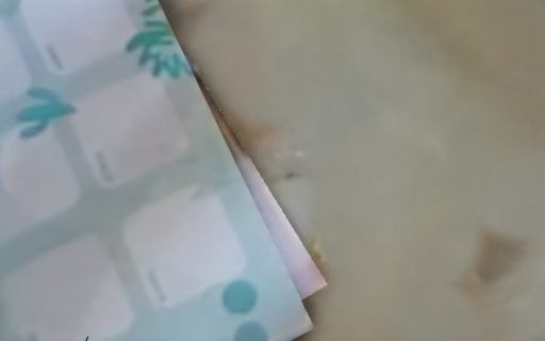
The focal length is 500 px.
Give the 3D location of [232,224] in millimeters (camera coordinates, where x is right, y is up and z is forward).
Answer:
(-24, -32, 301)

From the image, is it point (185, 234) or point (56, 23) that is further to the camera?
point (56, 23)

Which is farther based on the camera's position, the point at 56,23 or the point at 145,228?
the point at 56,23

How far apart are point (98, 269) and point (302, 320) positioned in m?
0.123

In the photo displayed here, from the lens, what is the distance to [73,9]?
322mm

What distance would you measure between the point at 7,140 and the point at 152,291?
0.421 ft

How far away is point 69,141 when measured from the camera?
0.307 meters

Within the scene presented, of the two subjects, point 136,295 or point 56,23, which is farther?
point 56,23

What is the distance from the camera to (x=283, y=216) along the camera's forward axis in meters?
0.310

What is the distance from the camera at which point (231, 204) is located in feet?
0.996

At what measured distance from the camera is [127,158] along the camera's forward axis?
12.07 inches

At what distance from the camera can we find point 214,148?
309 mm

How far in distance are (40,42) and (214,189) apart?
145mm

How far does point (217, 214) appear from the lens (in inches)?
11.90

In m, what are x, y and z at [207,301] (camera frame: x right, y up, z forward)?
(-0.038, -0.076, 0.293)

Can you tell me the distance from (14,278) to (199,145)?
132 millimetres

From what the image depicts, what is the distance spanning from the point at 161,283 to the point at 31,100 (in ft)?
0.457

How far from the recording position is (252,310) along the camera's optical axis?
29.3 cm

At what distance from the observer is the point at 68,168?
0.304 meters

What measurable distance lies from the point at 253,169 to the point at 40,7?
0.563ft

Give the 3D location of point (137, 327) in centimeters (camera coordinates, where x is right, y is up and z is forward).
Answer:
(-7.8, -9.1, 29.0)
